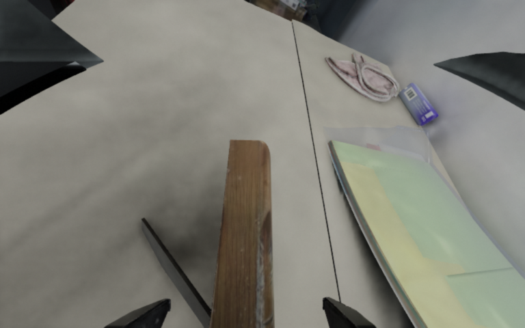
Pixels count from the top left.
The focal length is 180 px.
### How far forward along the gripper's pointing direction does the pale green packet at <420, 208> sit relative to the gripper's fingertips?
198 mm

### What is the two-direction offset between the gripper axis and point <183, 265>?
67 mm to the left and 29 mm down

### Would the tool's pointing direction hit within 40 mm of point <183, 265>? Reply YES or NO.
NO

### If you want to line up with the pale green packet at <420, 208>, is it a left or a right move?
Right

